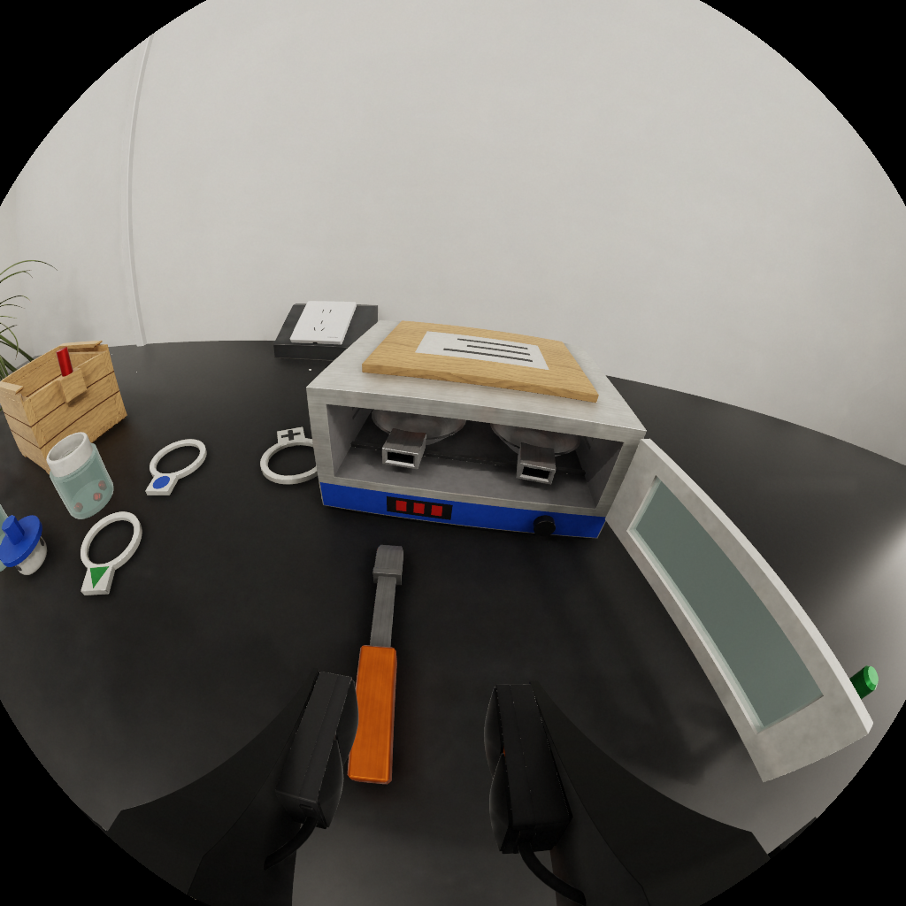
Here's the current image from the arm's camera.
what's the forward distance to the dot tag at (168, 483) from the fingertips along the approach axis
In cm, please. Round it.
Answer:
15 cm or so.
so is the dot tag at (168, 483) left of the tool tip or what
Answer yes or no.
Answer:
yes
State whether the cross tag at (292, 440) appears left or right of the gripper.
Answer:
Left, that's it.
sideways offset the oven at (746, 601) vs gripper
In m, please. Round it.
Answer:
0.14 m to the right, more or less.
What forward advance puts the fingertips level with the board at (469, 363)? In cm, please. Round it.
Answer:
Looks like 16 cm.
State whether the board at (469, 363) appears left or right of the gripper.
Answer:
Right, no doubt.
